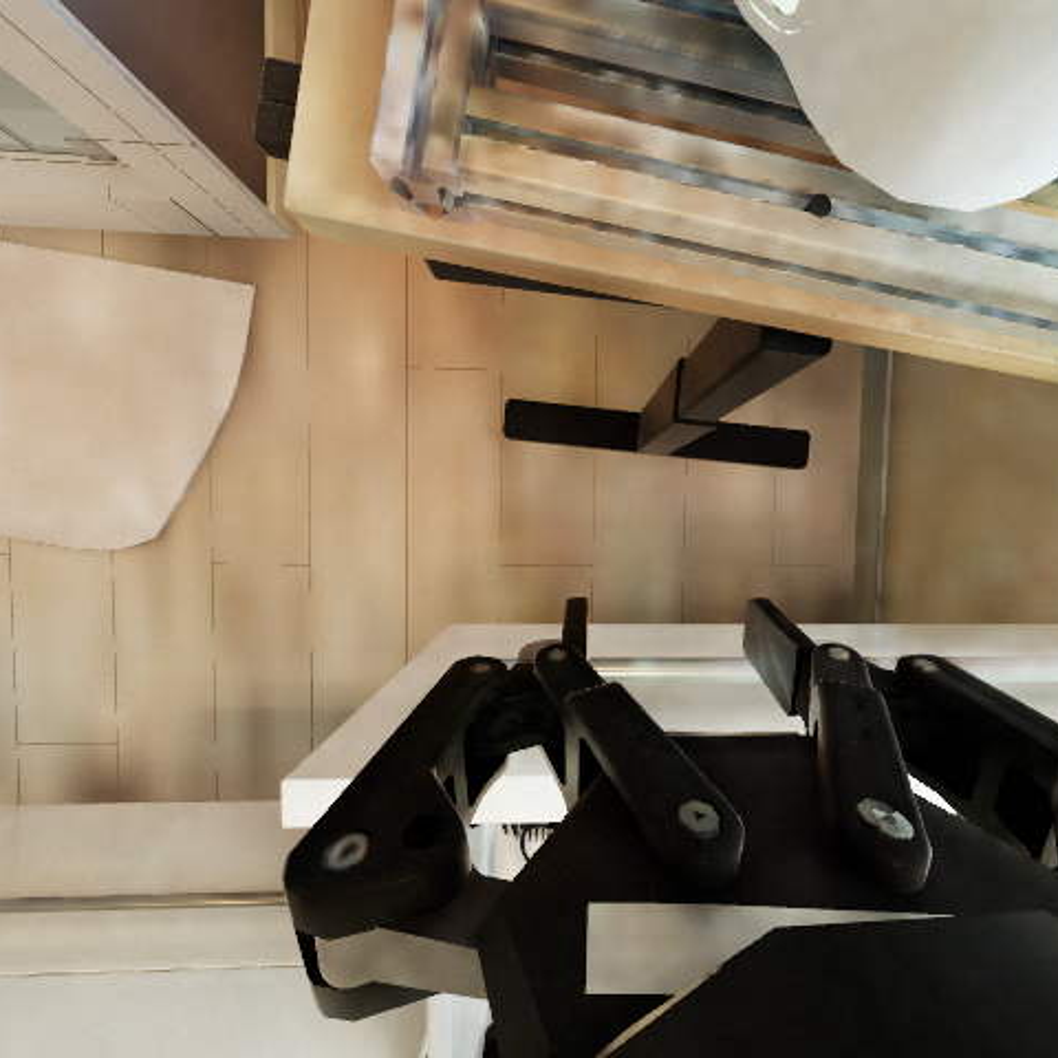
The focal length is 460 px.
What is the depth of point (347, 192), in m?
0.237
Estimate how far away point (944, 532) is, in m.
0.791
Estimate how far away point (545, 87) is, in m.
0.236
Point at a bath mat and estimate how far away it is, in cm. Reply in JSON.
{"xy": [120, 375], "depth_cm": 92.1}
